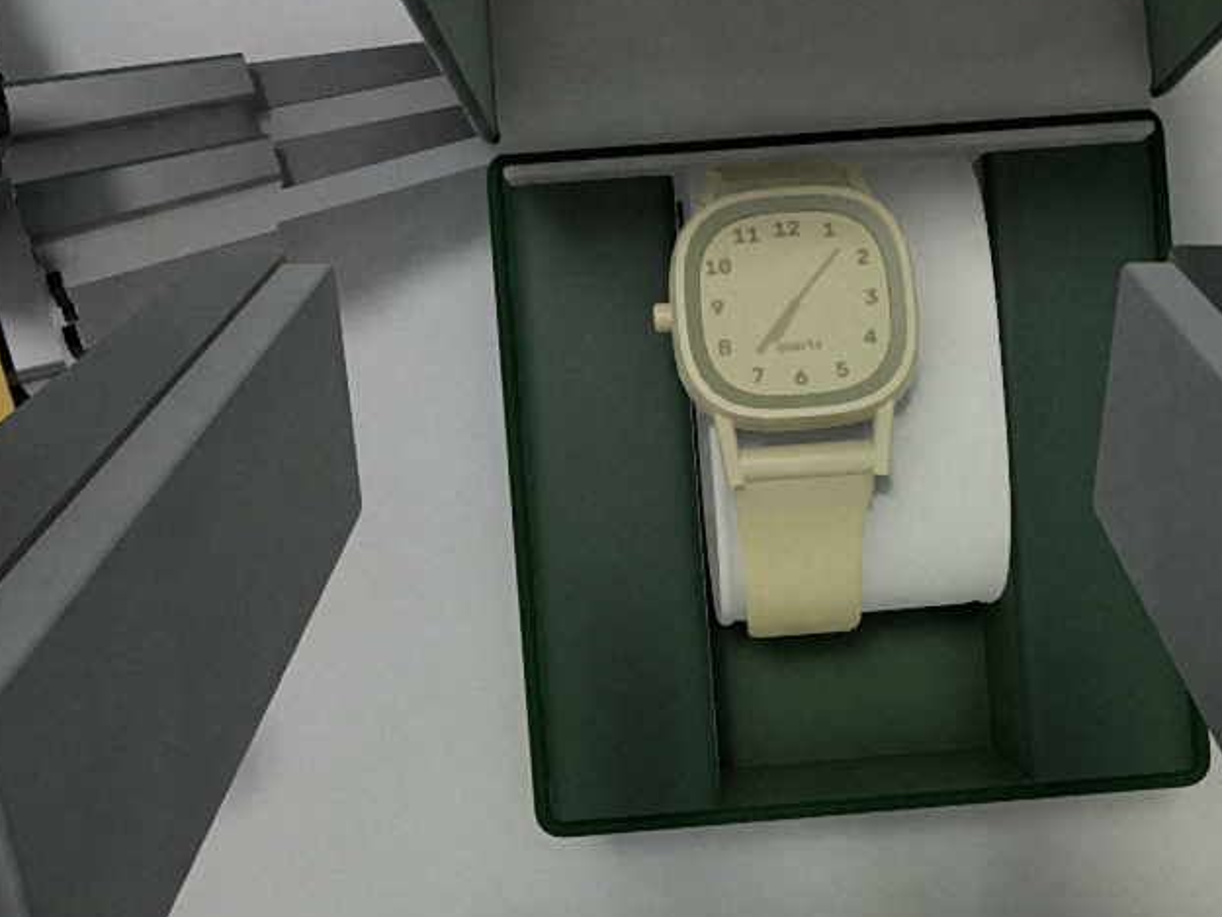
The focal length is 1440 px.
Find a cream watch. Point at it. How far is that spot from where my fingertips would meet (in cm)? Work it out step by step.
Where the fingertips would meet: at (729, 389), depth ≈ 9.3 cm
Cream watch: at (794, 259), depth ≈ 19.9 cm
Ahead = object depth - fingertip depth = 19.9 - 9.3 = 10.6 cm
Right of the fingertips ≈ 0.8 cm
Down from the fingertips ≈ -2.2 cm
Straight-line distance = sqrt(ahead^2 + right^2 + down^2) = sqrt(10.6^2 + 0.8^2 + (-2.2)^2) = 10.9 cm
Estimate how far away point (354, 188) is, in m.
0.226
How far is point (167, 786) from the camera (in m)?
0.062
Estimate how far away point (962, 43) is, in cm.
21.5
